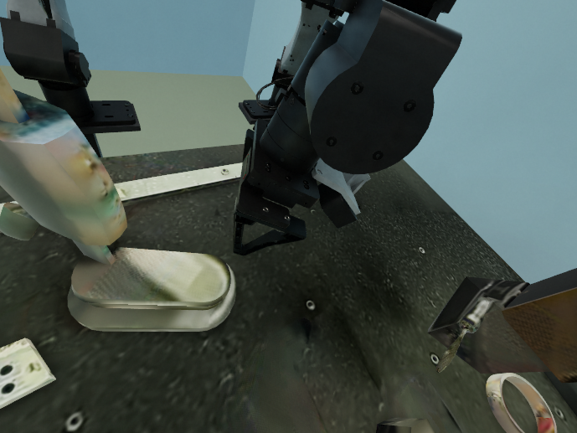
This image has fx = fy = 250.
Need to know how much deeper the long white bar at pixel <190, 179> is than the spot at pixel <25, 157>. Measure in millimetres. 310 millimetres behind.
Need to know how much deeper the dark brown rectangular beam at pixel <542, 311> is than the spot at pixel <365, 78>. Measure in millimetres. 123 millimetres behind.
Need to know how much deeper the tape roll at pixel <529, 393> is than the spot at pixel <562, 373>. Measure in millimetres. 187 millimetres behind.
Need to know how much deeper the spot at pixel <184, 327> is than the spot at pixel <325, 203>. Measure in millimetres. 51 millimetres behind.
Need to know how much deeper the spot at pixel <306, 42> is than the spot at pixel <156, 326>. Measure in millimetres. 143 millimetres behind.
